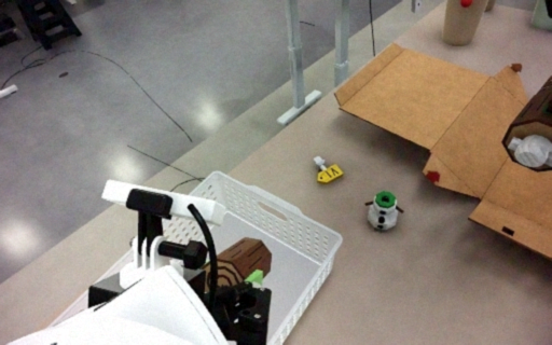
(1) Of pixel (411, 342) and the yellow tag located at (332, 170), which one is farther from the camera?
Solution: The yellow tag located at (332, 170) is farther.
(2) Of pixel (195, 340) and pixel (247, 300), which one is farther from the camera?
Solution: Pixel (247, 300) is farther.
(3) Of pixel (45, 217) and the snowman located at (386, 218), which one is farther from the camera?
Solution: Pixel (45, 217) is farther.
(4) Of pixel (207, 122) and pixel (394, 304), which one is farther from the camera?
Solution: Pixel (207, 122) is farther.
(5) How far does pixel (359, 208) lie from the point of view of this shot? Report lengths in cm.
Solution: 54 cm from the camera.
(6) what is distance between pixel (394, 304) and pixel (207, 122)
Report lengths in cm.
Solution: Approximately 192 cm.
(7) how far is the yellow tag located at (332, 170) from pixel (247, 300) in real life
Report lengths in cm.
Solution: 31 cm
